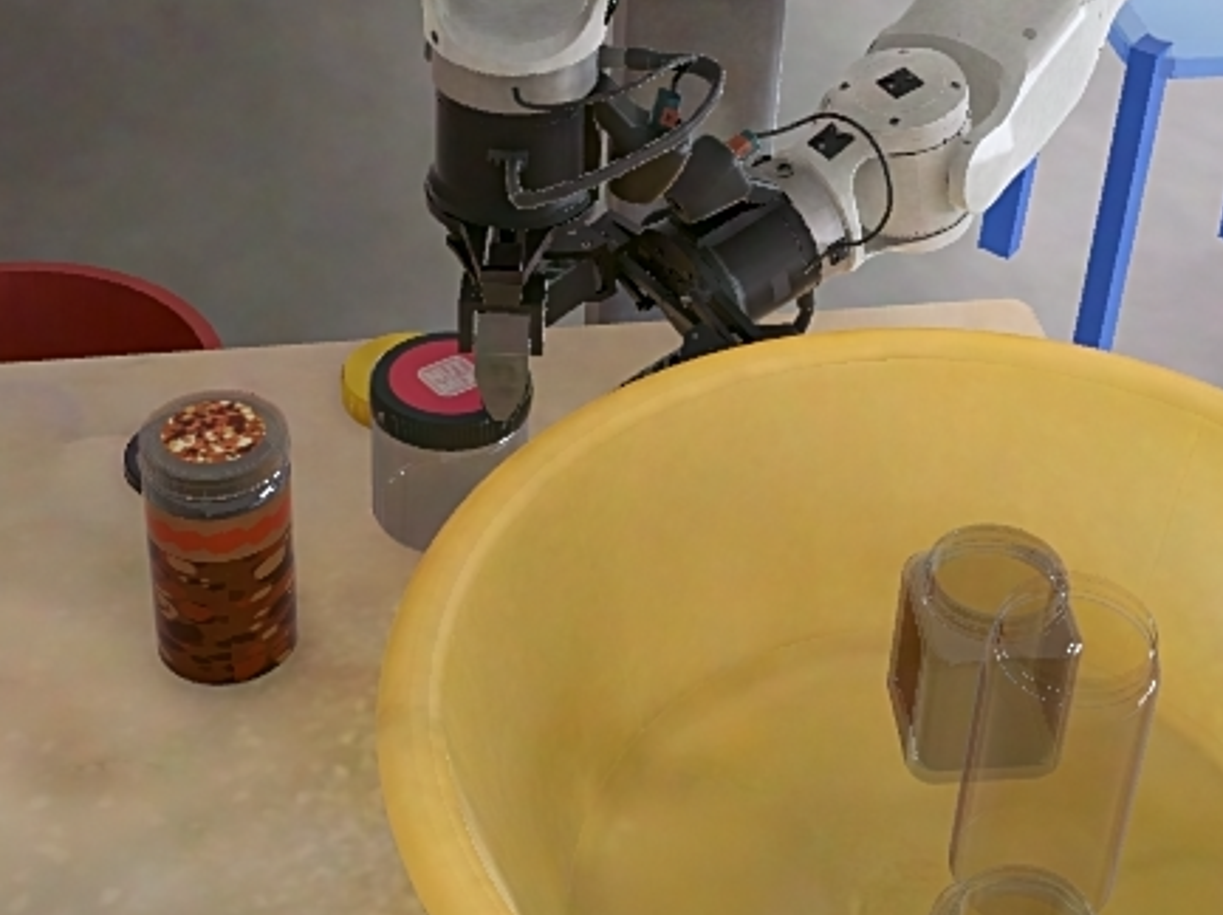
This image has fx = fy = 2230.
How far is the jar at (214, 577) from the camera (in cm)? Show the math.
Actual size ≈ 6.4 cm
Edges: (150, 584), (296, 570)
Apparent size = √((296 - 150)² + (584 - 570)²) = 147 px
Depth = focal length · actual size / apparent size = 2230 · 6.4 / 147 = 97.1 cm
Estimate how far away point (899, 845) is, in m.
0.99
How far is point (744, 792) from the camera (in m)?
1.01
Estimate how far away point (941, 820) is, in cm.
100.7
